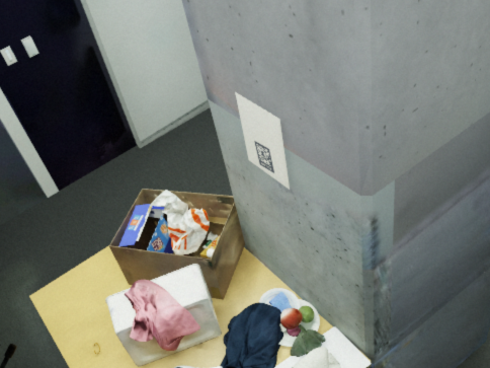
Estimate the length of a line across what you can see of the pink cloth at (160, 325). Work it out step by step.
True size ~ 28.0 cm
Endpoints: (125, 292), (179, 343)
Size in the image = sqrt((179 - 125)**2 + (343 - 292)**2) = 74 px
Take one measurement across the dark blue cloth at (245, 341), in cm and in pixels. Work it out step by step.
True size ~ 21.7 cm
Endpoints: (223, 336), (278, 350)
Size in the image = sqrt((278 - 223)**2 + (350 - 336)**2) = 57 px
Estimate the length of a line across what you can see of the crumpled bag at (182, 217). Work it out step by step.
True size ~ 28.5 cm
Endpoints: (168, 190), (198, 248)
Size in the image = sqrt((198 - 168)**2 + (248 - 190)**2) = 65 px
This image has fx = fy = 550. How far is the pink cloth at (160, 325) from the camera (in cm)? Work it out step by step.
Depth = focal length * true size / size in the image = 550 * 28.0 / 74 = 208.1 cm
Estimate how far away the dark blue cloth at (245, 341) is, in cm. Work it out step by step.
Depth = focal length * true size / size in the image = 550 * 21.7 / 57 = 209.4 cm
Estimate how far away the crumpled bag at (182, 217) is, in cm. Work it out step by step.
Depth = focal length * true size / size in the image = 550 * 28.5 / 65 = 241.2 cm
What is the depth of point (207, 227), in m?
2.411
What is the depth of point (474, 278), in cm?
213.5
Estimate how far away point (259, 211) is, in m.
2.077
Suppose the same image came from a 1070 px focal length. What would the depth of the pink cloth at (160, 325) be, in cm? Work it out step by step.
Depth = focal length * true size / size in the image = 1070 * 28.0 / 74 = 404.9 cm
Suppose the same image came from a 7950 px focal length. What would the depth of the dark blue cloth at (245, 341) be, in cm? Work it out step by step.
Depth = focal length * true size / size in the image = 7950 * 21.7 / 57 = 3026.6 cm
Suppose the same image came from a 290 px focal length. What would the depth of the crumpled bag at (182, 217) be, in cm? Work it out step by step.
Depth = focal length * true size / size in the image = 290 * 28.5 / 65 = 127.2 cm
